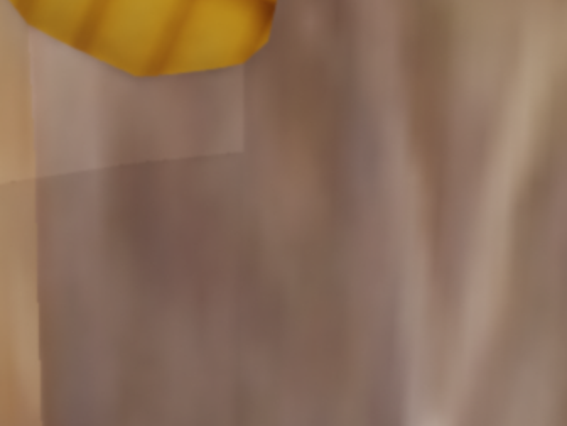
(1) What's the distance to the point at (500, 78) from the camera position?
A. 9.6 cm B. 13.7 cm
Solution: A.
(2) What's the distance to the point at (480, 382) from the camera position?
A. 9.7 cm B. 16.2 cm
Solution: A.
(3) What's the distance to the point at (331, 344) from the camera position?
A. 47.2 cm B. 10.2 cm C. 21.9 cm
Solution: B.
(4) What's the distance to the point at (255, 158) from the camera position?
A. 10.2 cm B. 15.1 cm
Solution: A.
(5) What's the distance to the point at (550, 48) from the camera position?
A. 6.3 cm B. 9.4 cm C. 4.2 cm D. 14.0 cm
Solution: B.
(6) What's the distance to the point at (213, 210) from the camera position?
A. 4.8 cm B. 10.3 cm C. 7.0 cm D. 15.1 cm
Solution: B.
